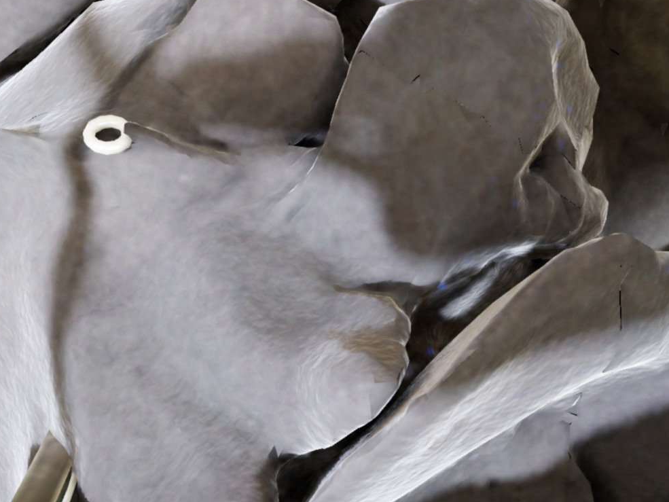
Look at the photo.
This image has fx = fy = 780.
Prompt: Is it the spot at (485, 342) or the spot at (51, 472) that's closer to the camera?
Response: spot at (485, 342)

Prompt: Distance of the spot at (616, 444) from the lens in mm? Leave out the unit.
Response: 113

Prompt: Depth to the spot at (411, 261), please. Report lengths in mm. Leave out the unit.
Response: 104

Prompt: Need depth of the spot at (221, 423) from the camera. Report lengths in mm. Leave out the unit.
Response: 98

Prompt: What's the distance to the spot at (503, 54) from the camera position in mm? Leave out the unit.
Response: 102

Prompt: In this picture, how far from the camera is the spot at (360, 147) in mm? Leave out the unit.
Response: 105

